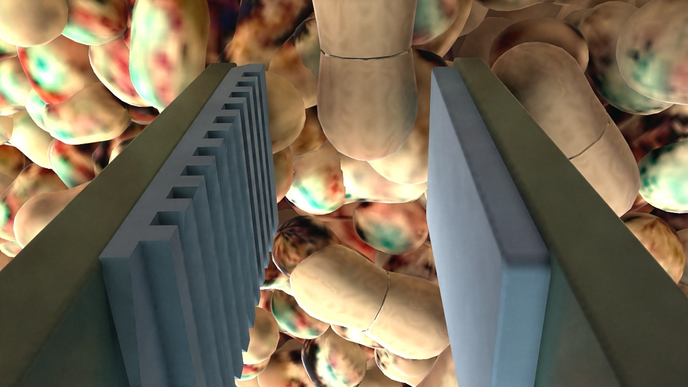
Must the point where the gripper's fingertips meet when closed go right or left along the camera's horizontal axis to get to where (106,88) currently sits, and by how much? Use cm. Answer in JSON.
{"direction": "left", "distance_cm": 4.3}

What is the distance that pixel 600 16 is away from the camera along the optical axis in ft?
0.298

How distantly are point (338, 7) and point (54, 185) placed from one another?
106 millimetres

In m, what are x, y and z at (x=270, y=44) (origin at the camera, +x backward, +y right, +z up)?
(-0.089, -0.011, 0.022)

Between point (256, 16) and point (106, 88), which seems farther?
point (106, 88)

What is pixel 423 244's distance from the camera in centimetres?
11.2

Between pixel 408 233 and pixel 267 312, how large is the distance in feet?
0.133

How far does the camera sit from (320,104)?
0.081 metres

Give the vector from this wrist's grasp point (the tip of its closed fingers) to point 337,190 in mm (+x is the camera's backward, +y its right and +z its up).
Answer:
(-17, -1, -6)

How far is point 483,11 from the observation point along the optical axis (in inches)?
3.86

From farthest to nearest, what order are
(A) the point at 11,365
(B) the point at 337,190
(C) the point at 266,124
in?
(B) the point at 337,190 → (C) the point at 266,124 → (A) the point at 11,365

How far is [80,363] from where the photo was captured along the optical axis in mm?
36

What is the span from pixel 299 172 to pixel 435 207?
0.103ft

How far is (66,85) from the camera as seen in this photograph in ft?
0.350

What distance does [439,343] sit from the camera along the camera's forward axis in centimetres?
10.2

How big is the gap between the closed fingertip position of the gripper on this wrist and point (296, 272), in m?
0.027

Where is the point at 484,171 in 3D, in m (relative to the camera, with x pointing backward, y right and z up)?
(-0.050, 0.012, 0.002)

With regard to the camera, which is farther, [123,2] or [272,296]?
[272,296]

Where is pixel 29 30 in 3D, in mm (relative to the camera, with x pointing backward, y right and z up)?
(-83, -43, 22)

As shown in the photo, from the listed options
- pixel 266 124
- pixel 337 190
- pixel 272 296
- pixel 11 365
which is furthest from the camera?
pixel 272 296

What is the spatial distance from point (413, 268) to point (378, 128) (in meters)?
0.039

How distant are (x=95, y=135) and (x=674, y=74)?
0.307ft

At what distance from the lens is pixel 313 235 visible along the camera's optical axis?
0.102 metres

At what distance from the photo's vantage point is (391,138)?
0.080 m

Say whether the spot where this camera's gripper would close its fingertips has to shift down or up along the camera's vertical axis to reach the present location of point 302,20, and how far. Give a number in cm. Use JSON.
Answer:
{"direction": "up", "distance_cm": 1.9}

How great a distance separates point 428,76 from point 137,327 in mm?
60

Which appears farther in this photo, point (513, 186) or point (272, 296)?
point (272, 296)
